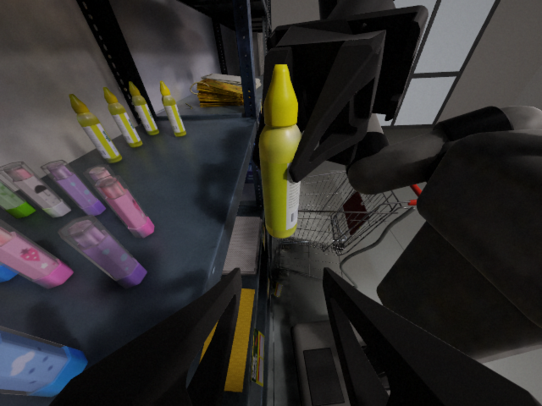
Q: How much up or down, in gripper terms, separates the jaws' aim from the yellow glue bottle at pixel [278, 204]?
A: Looks like 33 mm up.
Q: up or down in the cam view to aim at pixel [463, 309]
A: Down in the wrist-cam view.
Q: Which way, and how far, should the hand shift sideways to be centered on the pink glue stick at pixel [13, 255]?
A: Maybe 213 mm to the left.
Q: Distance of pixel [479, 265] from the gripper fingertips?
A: Distance is 247 mm.
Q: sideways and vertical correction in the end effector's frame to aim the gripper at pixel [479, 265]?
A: You'd move 226 mm to the right and 55 mm down.
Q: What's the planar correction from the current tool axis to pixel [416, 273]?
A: The in-plane displacement from the gripper axis to pixel [416, 273] amounts to 252 mm to the right and 154 mm down.
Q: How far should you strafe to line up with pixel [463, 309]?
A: Roughly 259 mm to the right for pixel [463, 309].
